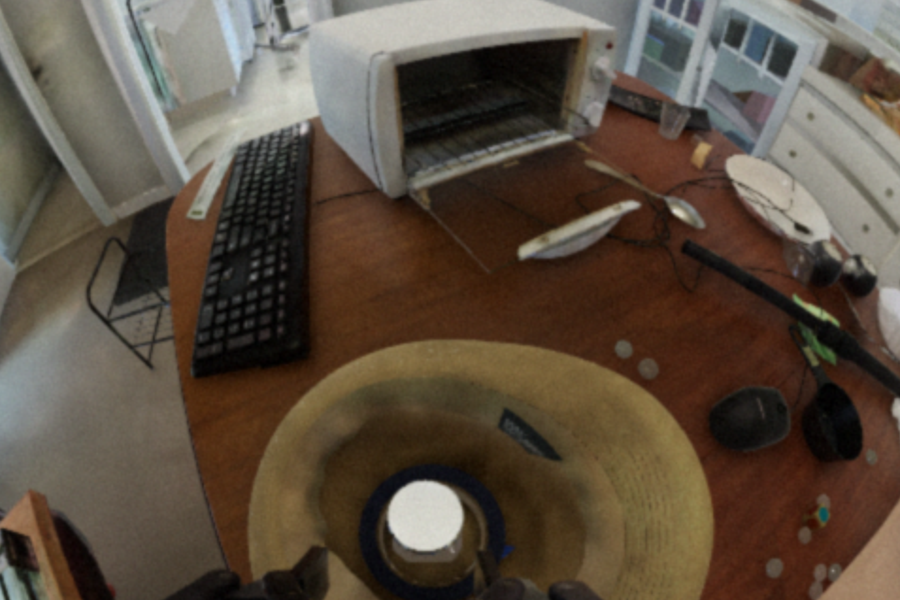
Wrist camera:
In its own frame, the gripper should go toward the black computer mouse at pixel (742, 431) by 30.6 cm right and 3.8 cm up.
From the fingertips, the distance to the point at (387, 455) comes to 16.1 cm.
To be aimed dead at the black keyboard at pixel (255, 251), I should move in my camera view up.
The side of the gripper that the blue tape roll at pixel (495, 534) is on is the right.
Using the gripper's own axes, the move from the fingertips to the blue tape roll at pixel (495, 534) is 5.9 cm right, 2.5 cm down and 11.4 cm forward.
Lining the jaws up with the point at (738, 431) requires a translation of 30.3 cm right and 3.8 cm up.
